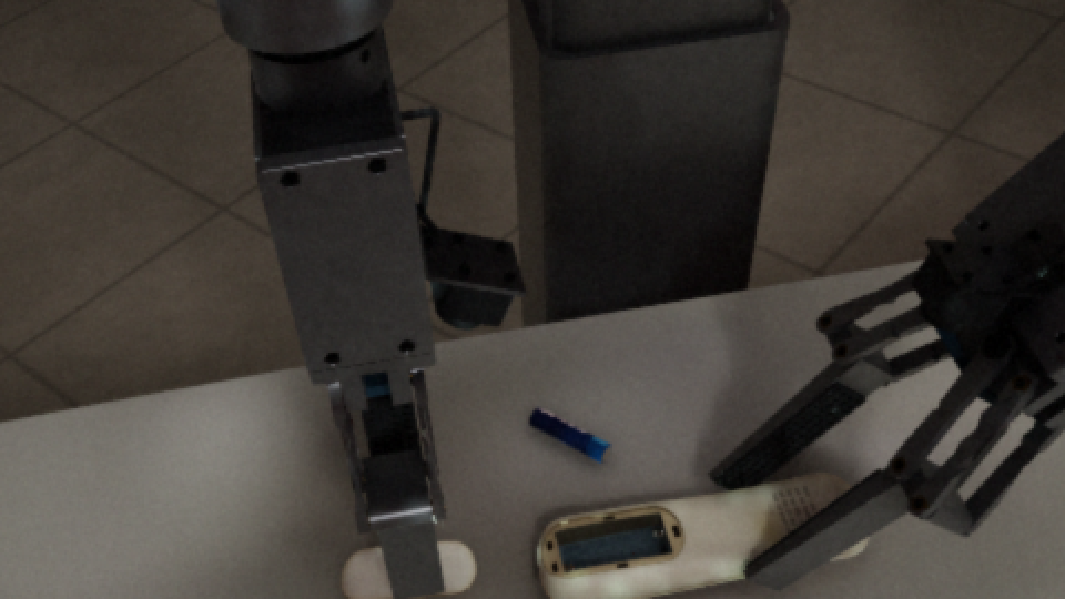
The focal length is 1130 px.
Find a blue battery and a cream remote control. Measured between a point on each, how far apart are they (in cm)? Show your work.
Blue battery: pixel (597, 449), depth ≈ 54.3 cm
Cream remote control: pixel (671, 533), depth ≈ 49.5 cm
Offset in the image plane ≈ 4.5 cm
Depth offset = 54.3 − 49.5 = 4.8 cm
Straight-line distance = √(offset in the image plane² + depth offset²) = √(4.5² + 4.8²) = 6.6 cm
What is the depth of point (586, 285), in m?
0.735
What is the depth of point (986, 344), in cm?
40.9
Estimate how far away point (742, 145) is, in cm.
66.7
